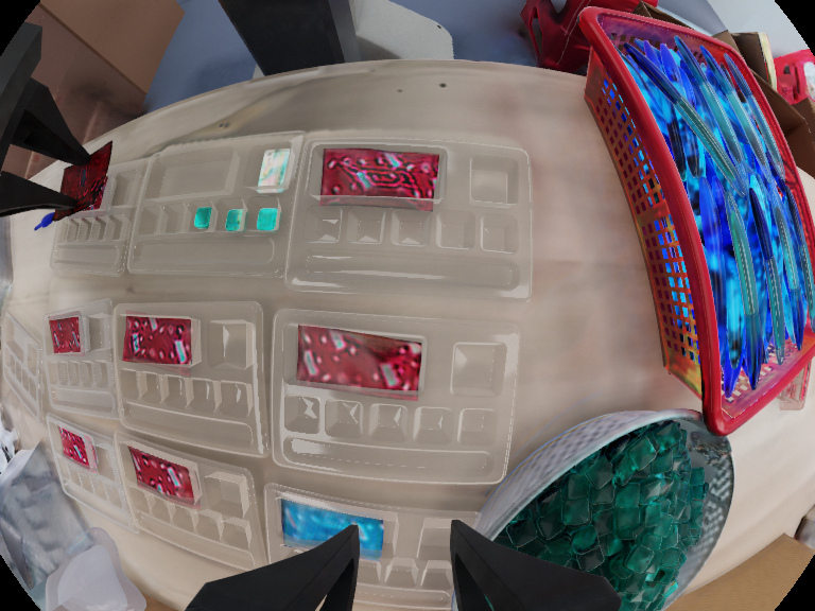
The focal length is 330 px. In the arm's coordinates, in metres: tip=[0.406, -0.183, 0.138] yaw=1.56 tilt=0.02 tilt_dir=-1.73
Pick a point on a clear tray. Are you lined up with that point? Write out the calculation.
Clear tray: pixel (204, 519)
Spot straight below the gripper: (408, 454)
Error right in the image ≈ -0.168 m
Error up in the image ≈ -0.083 m
Image right, in the arm's axes = (cos(yaw), sin(yaw)) = (cos(1.56), sin(1.56)) = (0.011, 1.000)
Image up, in the arm's axes = (-sin(yaw), cos(yaw)) = (-1.000, 0.011)
Move = error right × image right + error up × image up = -0.168 × (0.011, 1.000) + (-0.083) × (-1.000, 0.011) = (0.081, -0.169) m
New position = tip + move = (0.406, -0.183) + (0.081, -0.169) = (0.487, -0.352) m
Distance to move = √(0.081² + (-0.169)²) = 0.187 m
Lined up (within 0.02 m)? 0.187 ≥ 0.02, so no
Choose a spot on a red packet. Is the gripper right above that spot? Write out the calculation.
Red packet: pixel (352, 169)
Spot straight below the gripper: (408, 454)
Error right in the image ≈ -0.035 m
Error up in the image ≈ 0.179 m
Image right, in the arm's axes = (cos(yaw), sin(yaw)) = (cos(1.56), sin(1.56)) = (0.011, 1.000)
Image up, in the arm's axes = (-sin(yaw), cos(yaw)) = (-1.000, 0.011)
Move = error right × image right + error up × image up = -0.035 × (0.011, 1.000) + 0.179 × (-1.000, 0.011) = (-0.179, -0.033) m
New position = tip + move = (0.406, -0.183) + (-0.179, -0.033) = (0.227, -0.216) m
Distance to move = √((-0.179)² + (-0.033)²) = 0.182 m
Lined up (within 0.02 m)? 0.182 ≥ 0.02, so no
